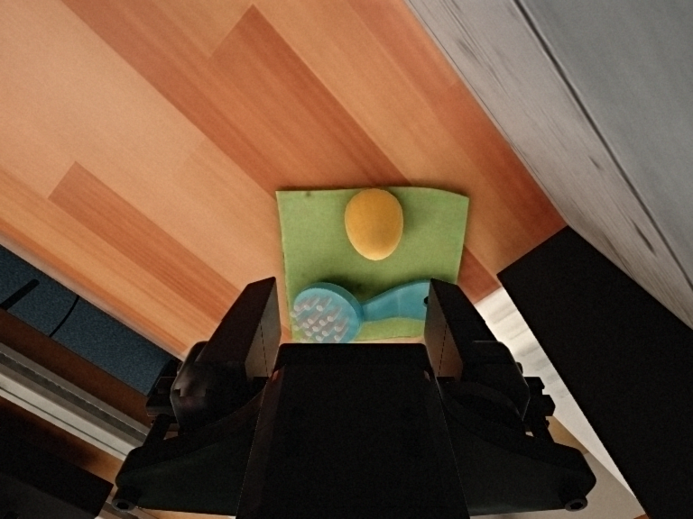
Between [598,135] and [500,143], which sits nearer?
[598,135]

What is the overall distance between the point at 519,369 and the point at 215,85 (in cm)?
18.6

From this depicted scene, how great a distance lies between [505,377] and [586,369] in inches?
4.01

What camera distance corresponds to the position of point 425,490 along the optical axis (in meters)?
0.047

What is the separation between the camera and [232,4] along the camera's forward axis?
0.183m

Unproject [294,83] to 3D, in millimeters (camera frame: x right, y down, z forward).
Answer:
(-26, -87, 199)

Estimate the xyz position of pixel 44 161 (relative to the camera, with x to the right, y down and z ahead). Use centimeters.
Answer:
(-16.3, -5.3, 21.8)

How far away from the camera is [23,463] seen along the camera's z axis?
281mm

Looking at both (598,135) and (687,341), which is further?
(687,341)

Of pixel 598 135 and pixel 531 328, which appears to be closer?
pixel 598 135

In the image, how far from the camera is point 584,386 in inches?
6.51

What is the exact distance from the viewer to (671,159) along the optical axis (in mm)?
71

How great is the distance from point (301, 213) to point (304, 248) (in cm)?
2.2

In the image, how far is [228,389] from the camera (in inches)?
3.77

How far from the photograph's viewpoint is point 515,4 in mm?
81

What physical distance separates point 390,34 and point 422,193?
0.079 metres

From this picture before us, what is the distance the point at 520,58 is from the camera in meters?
0.101
